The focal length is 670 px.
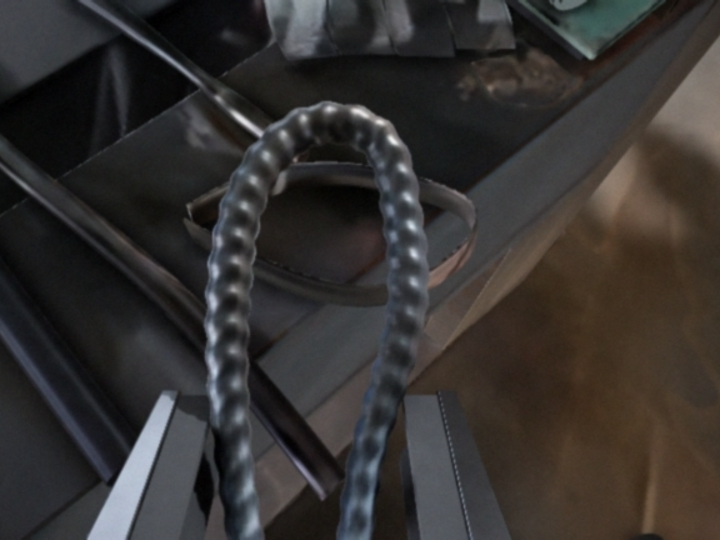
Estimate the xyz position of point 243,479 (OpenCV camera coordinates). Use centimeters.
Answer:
(-2.4, 4.3, 13.6)

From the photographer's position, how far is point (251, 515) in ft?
0.446

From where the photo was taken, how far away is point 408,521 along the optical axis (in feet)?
0.450

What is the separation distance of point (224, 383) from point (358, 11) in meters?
0.298

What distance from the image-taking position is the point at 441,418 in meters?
0.142

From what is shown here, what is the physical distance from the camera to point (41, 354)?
0.312m

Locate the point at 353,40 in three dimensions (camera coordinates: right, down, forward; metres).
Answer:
(-0.004, -0.133, 0.390)

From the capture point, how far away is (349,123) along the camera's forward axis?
15.9 cm

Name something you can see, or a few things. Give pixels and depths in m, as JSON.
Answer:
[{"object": "long bent rod", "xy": [64, 210], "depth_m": 0.349}]

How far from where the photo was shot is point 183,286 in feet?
1.123

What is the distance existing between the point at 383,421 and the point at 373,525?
0.021 meters

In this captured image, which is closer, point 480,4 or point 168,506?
point 168,506

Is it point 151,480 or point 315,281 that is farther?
point 315,281

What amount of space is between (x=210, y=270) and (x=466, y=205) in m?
0.225

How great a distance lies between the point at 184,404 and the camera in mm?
144

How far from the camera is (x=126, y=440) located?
302 millimetres

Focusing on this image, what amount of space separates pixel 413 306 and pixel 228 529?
0.060 metres

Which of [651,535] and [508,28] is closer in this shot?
[508,28]
